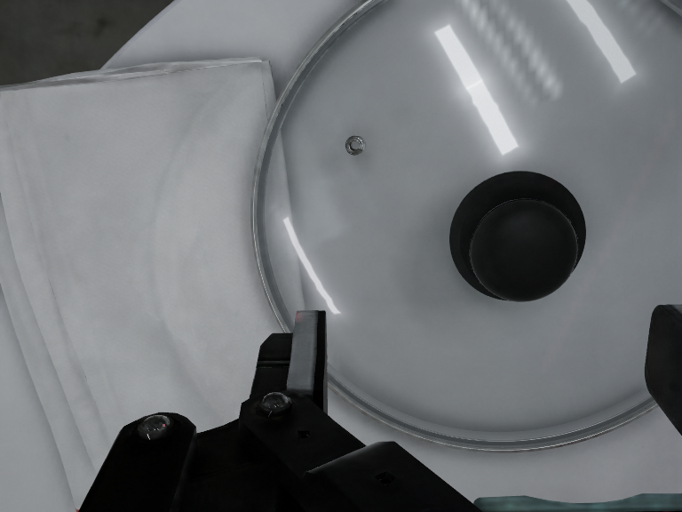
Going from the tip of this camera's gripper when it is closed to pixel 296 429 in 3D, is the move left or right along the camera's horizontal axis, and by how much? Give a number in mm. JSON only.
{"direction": "left", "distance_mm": 39}

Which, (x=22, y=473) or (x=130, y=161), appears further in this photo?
(x=22, y=473)

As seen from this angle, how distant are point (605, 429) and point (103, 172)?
0.283 m

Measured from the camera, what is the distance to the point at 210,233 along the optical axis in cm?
36.5

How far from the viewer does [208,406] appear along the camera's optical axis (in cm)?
39.5

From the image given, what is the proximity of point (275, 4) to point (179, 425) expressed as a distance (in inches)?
10.34

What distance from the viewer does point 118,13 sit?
1.068m

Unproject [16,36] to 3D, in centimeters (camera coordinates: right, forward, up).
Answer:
(-48.7, 109.0, 33.0)

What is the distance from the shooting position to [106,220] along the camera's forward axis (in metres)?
0.361

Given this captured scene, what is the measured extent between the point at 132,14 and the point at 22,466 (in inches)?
31.77

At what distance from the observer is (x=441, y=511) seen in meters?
0.086

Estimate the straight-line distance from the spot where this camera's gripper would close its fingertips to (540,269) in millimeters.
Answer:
139

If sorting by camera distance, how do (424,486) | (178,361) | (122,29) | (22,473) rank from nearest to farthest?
(424,486) < (178,361) < (22,473) < (122,29)

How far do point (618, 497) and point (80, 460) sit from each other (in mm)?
301

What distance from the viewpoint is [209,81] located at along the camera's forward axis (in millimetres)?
337

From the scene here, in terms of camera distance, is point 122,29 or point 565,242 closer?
point 565,242

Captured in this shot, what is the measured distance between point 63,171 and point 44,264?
4.8 cm

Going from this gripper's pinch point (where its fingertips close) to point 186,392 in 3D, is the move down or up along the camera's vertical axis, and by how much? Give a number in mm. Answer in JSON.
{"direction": "down", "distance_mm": 57}

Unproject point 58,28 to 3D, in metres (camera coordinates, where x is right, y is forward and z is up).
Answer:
(-0.421, 1.082, 0.338)

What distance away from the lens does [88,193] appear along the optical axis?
0.354 meters

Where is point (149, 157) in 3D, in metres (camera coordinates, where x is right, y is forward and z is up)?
(-0.092, 0.350, 0.047)

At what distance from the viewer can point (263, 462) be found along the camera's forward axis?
0.359 feet

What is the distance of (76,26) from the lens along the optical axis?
1.078m

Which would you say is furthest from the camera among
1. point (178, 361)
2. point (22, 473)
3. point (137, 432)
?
point (22, 473)

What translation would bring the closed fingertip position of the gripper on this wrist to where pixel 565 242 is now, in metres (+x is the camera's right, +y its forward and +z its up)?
(0.059, 0.127, 0.023)

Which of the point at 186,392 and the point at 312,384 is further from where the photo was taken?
the point at 186,392

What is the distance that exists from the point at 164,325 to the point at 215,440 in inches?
10.85
